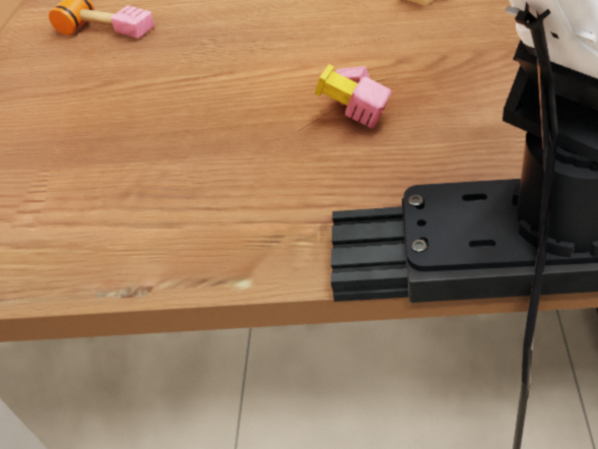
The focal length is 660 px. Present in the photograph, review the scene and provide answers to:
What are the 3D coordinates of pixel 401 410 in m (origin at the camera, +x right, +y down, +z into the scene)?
(0.181, 0.327, 1.149)

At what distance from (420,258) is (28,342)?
3.930 ft

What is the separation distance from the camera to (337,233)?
42.1cm

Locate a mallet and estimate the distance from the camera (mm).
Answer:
(71, 10), 683 mm

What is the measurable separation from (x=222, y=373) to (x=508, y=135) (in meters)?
0.899

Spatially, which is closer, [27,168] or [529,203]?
[529,203]

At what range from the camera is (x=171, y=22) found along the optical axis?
2.262ft

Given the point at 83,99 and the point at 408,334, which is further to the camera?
the point at 408,334

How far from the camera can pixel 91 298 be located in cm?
44.1

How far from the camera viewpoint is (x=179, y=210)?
487 millimetres

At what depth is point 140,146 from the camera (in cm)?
54.8

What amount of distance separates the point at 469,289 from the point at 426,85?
227mm

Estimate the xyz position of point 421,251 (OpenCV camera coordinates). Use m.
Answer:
(0.073, 0.016, 0.390)

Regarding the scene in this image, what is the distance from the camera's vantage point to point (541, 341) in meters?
1.198

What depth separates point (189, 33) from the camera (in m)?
0.669

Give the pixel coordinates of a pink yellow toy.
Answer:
(349, 90)

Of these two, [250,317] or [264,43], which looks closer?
[250,317]

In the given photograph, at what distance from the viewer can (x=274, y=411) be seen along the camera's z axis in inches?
46.82

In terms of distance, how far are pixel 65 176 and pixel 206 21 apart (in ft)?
0.783
